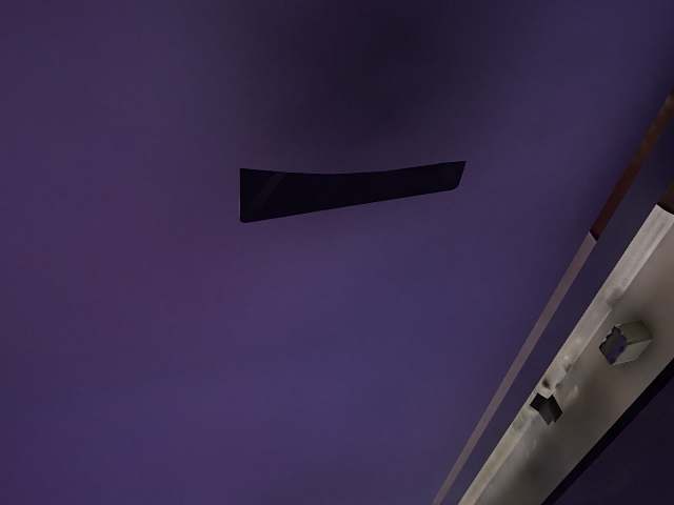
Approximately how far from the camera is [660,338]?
34.4 cm

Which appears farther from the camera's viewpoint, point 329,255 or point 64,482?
point 64,482

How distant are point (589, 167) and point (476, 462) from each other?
12.12 inches

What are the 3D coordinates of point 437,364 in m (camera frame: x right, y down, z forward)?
(0.053, 0.059, 0.365)

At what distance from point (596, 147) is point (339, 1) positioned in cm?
12.9

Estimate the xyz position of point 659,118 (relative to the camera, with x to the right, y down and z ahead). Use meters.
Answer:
(0.119, -0.049, 0.257)

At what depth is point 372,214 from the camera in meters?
0.252

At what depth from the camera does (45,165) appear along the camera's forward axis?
19.2cm

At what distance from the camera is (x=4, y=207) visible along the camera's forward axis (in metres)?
0.199

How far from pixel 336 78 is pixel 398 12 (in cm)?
2.5

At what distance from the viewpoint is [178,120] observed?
19.4cm

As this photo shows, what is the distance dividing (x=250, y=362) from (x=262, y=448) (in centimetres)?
9.5

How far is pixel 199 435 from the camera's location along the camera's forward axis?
34.5cm

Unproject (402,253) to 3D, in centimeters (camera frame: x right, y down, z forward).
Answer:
(2.6, 0.0, 27.7)

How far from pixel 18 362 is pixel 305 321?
0.111 meters

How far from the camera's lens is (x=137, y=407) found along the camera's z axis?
1.007 feet

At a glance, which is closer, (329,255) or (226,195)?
(226,195)

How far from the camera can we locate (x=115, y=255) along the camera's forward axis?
228 mm

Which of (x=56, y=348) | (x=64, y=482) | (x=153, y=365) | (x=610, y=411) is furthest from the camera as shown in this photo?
(x=610, y=411)

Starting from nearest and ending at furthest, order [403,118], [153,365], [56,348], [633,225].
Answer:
1. [403,118]
2. [56,348]
3. [153,365]
4. [633,225]

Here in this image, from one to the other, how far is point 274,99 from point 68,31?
0.188 ft

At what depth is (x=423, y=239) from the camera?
0.274 meters

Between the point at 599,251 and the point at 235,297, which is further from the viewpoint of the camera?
the point at 599,251
